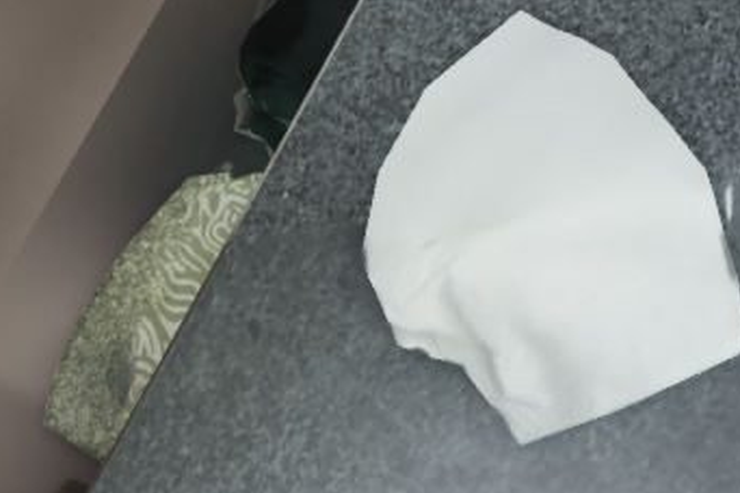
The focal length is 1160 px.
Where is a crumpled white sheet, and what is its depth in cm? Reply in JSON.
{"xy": [505, 238], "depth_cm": 48.6}
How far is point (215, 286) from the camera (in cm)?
49.0
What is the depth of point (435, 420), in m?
0.476
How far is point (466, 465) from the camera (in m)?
0.472
